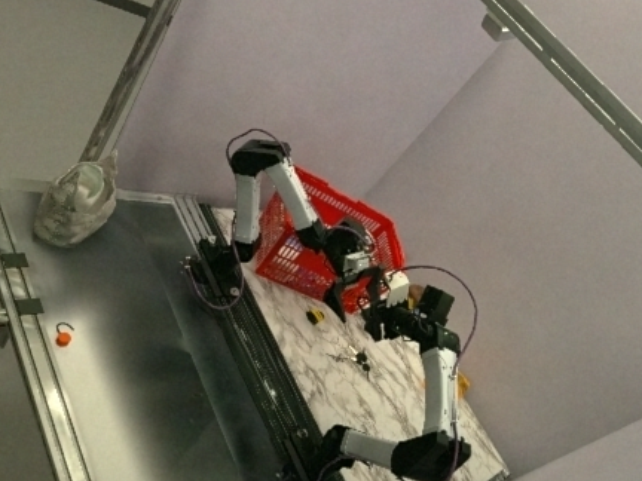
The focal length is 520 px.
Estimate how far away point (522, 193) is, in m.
1.724
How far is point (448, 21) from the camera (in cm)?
156.2
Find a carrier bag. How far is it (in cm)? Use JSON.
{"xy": [70, 199], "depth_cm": 109.8}
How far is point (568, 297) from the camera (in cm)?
163.2
